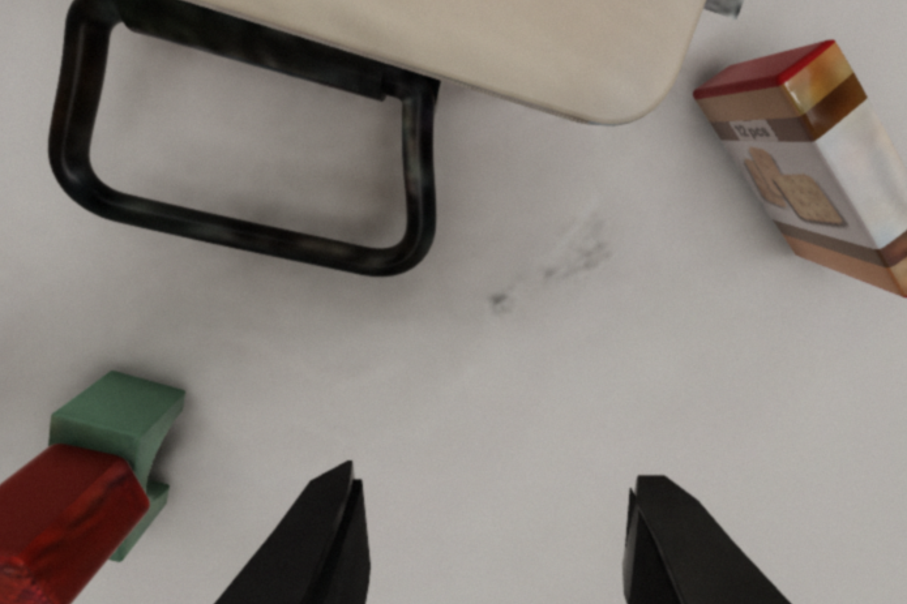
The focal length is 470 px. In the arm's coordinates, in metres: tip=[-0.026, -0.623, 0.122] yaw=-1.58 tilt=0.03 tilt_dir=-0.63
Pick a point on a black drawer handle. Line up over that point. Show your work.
Black drawer handle: at (159, 18)
Spot straight below the gripper: (484, 327)
Error right in the picture ≈ -0.074 m
Error up in the picture ≈ 0.100 m
Picture right, in the arm's axes = (cos(yaw), sin(yaw)) = (cos(-1.58), sin(-1.58)) = (-0.009, -1.000)
Picture up, in the arm's axes = (-sin(yaw), cos(yaw)) = (1.000, -0.009)
Move = error right × picture right + error up × picture up = -0.074 × (-0.009, -1.000) + 0.100 × (1.000, -0.009) = (0.101, 0.073) m
New position = tip + move = (-0.026, -0.623) + (0.101, 0.073) = (0.075, -0.550) m
Distance to move = √(0.101² + 0.073²) = 0.125 m
Lined up before the move (within 0.02 m)? 0.125 ≥ 0.02, so no
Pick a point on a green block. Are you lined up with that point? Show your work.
Green block: at (118, 399)
Spot straight below the gripper: (484, 327)
Error right in the picture ≈ -0.136 m
Error up in the picture ≈ -0.020 m
Picture right, in the arm's axes = (cos(yaw), sin(yaw)) = (cos(-1.58), sin(-1.58)) = (-0.009, -1.000)
Picture up, in the arm's axes = (-sin(yaw), cos(yaw)) = (1.000, -0.009)
Move = error right × picture right + error up × picture up = -0.136 × (-0.009, -1.000) + (-0.020) × (1.000, -0.009) = (-0.019, 0.136) m
New position = tip + move = (-0.026, -0.623) + (-0.019, 0.136) = (-0.045, -0.487) m
Distance to move = √((-0.019)² + 0.136²) = 0.137 m
Lined up (within 0.02 m)? 0.137 ≥ 0.02, so no
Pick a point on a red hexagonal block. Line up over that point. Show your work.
Red hexagonal block: at (33, 570)
Spot straight below the gripper: (484, 327)
Error right in the picture ≈ -0.124 m
Error up in the picture ≈ -0.039 m
Picture right, in the arm's axes = (cos(yaw), sin(yaw)) = (cos(-1.58), sin(-1.58)) = (-0.009, -1.000)
Picture up, in the arm's axes = (-sin(yaw), cos(yaw)) = (1.000, -0.009)
Move = error right × picture right + error up × picture up = -0.124 × (-0.009, -1.000) + (-0.039) × (1.000, -0.009) = (-0.038, 0.124) m
New position = tip + move = (-0.026, -0.623) + (-0.038, 0.124) = (-0.064, -0.499) m
Distance to move = √((-0.038)² + 0.124²) = 0.130 m
Lined up before the move (within 0.02 m)? 0.130 ≥ 0.02, so no
